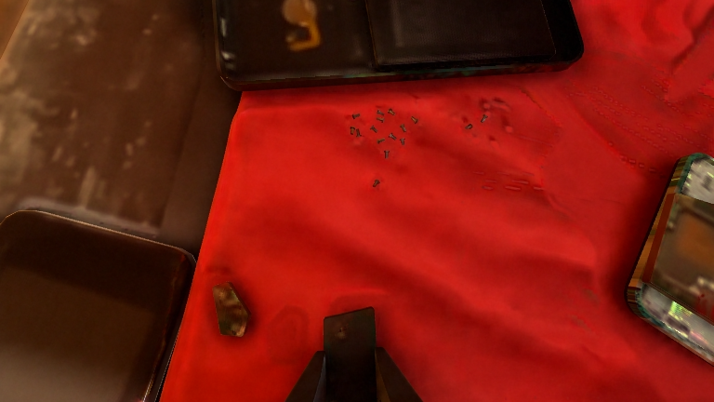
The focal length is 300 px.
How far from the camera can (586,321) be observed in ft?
0.367

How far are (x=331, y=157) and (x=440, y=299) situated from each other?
0.219 ft

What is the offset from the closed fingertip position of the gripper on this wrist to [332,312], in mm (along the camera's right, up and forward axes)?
(-6, 17, 2)

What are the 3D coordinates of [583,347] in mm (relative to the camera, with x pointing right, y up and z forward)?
(83, -53, 108)

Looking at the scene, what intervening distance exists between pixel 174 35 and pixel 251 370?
15.7cm

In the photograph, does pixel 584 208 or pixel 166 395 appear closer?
pixel 166 395

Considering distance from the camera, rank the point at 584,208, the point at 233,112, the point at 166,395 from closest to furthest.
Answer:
the point at 166,395 < the point at 584,208 < the point at 233,112

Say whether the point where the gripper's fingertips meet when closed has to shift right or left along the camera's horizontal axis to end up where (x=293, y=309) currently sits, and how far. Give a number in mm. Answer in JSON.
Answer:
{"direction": "left", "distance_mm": 20}

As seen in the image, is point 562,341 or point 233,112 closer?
point 562,341

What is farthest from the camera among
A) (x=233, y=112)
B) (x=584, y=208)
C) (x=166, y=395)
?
(x=233, y=112)

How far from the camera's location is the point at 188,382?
3.83 inches

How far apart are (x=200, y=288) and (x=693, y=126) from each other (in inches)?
8.40

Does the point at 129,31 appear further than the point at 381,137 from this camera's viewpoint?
Yes

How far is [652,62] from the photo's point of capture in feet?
0.449

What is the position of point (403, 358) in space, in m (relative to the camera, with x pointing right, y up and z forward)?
(0.016, -0.054, 0.101)

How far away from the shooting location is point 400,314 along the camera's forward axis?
105mm

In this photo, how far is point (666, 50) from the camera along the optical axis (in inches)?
5.42

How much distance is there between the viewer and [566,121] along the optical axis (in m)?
0.130

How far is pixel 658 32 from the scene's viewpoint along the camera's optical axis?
5.44 inches

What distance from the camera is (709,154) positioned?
0.412ft

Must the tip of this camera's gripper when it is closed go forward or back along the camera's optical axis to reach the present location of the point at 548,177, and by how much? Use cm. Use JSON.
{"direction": "forward", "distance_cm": 1.9}

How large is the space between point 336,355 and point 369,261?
3.3cm

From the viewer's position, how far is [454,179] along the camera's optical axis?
0.116 m

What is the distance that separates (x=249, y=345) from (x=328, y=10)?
141 millimetres

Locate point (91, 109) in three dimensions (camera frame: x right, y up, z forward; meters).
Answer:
(-0.125, 0.043, 0.139)

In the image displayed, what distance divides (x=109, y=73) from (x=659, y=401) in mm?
263

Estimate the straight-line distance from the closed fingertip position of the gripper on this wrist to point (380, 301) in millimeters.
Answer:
23
